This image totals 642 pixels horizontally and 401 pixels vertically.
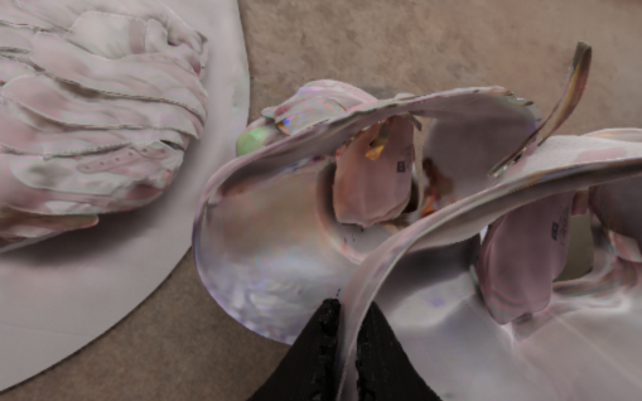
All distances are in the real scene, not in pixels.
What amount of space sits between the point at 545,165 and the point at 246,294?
12.8 centimetres

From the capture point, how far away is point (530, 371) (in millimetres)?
123

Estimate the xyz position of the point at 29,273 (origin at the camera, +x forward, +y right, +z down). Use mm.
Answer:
(581, -398, 101)

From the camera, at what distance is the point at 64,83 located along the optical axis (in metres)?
0.481

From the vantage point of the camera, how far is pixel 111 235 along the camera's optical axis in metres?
0.600

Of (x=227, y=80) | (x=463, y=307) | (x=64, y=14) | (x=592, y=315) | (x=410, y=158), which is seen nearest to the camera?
(x=463, y=307)

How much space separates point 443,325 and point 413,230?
0.067 meters

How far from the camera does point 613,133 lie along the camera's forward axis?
173 mm

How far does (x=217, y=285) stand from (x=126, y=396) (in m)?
0.529

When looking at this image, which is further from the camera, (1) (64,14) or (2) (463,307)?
(1) (64,14)

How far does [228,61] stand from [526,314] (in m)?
0.645

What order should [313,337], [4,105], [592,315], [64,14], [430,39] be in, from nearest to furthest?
[313,337] < [592,315] < [4,105] < [64,14] < [430,39]

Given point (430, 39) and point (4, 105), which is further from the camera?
point (430, 39)

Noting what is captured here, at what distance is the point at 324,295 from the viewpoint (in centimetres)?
18.5

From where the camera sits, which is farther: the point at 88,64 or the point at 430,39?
the point at 430,39

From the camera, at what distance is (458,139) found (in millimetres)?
301

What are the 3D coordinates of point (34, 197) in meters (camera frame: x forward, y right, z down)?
(0.483, -0.325, -0.004)

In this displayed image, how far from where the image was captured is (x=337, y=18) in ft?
2.390

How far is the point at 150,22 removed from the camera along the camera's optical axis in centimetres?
55.8

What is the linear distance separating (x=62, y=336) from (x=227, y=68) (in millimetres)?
471

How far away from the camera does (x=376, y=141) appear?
0.220 meters

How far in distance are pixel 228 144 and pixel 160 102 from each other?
14.2cm

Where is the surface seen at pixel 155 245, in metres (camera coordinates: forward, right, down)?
(0.601, -0.241, 0.068)
